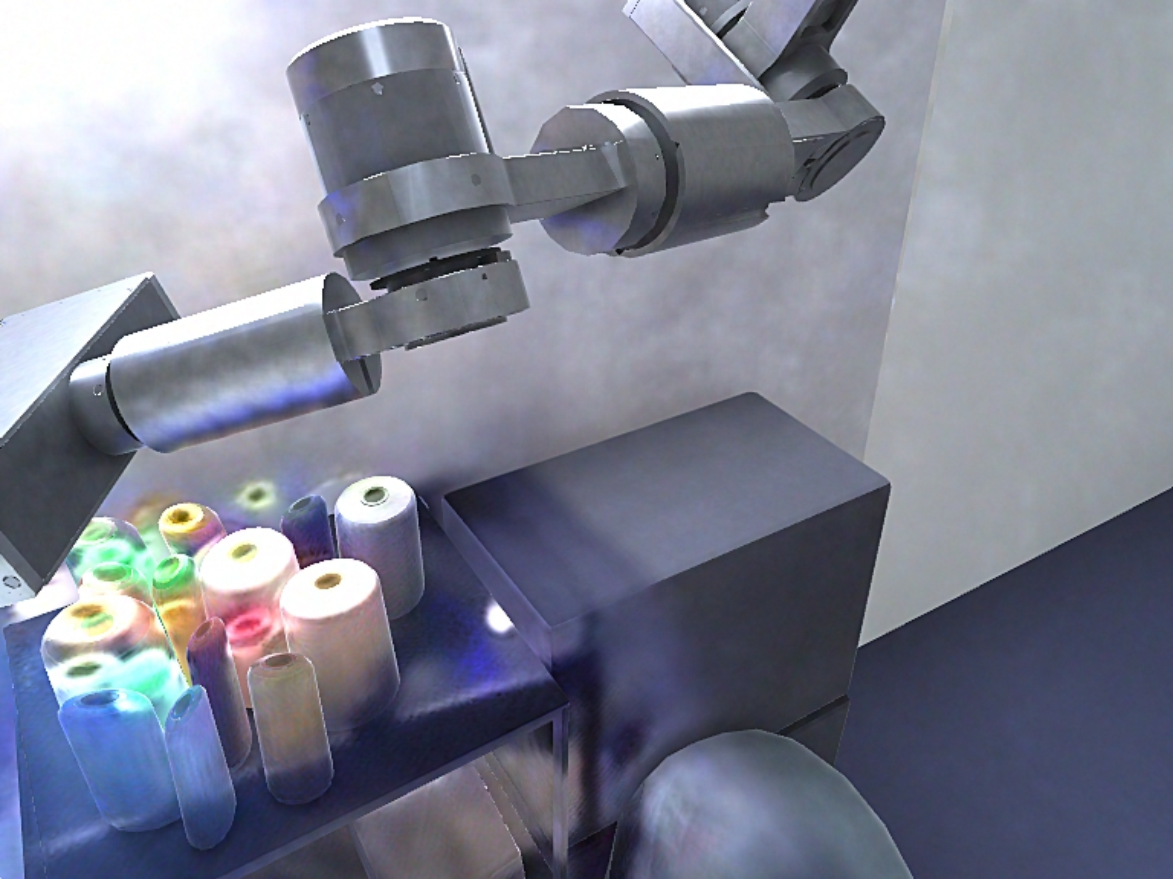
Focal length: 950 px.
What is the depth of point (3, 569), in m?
0.30
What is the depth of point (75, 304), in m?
0.41
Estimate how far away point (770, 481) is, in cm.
87.9
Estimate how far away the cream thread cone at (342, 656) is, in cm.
61.3
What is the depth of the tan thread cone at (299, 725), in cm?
53.3
